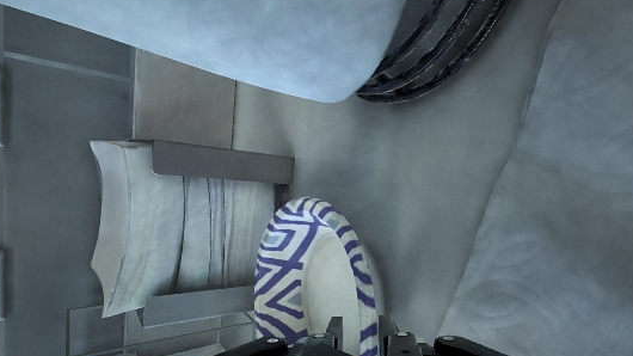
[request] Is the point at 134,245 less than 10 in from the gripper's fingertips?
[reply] yes
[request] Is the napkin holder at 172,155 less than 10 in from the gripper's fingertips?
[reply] yes
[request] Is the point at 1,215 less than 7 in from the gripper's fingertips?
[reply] no
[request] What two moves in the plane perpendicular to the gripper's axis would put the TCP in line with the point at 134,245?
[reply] left: 6.5 in; up: 1.8 in
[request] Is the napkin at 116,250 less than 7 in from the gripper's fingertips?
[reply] no
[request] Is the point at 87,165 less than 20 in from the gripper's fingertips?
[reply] yes
